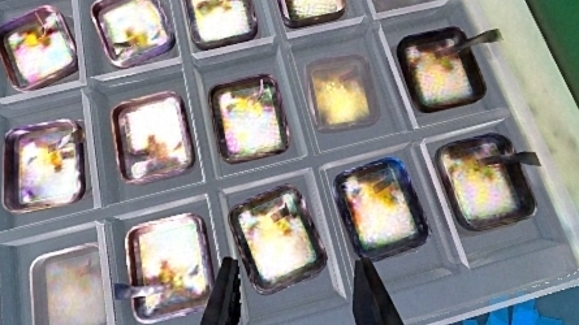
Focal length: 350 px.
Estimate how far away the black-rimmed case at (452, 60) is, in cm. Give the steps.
True span ≈ 4.8 cm
Opposite edges: (445, 27), (462, 106)
Span in the image = sqrt((462 - 445)^2 + (106 - 27)^2) = 81 px
Depth = focal length * true span / span in the image = 350 * 4.8 / 81 = 20.7 cm
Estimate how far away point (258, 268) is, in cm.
17.5
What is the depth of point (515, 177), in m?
0.185
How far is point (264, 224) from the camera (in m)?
0.180
